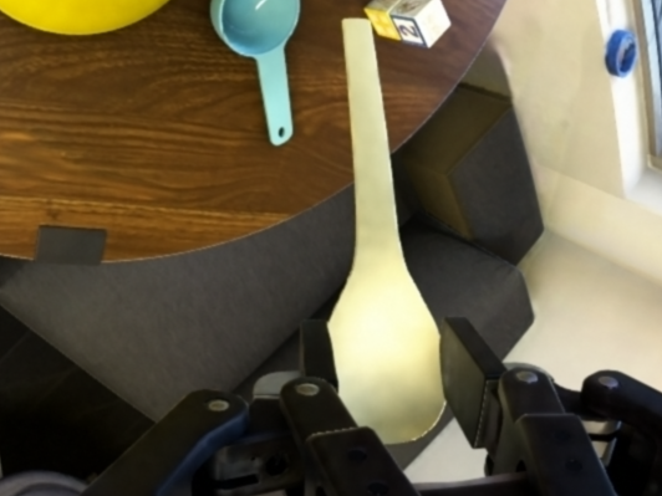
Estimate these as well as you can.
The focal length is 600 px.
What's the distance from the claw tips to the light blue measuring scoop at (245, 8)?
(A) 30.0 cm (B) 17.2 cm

(A)

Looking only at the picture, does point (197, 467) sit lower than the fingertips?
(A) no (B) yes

(B)

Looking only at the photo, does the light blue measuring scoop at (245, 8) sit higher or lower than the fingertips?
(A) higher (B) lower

(A)

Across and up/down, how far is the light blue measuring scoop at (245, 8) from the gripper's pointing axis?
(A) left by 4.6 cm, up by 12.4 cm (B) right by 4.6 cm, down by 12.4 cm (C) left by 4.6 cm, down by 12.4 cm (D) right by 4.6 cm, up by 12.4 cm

(A)

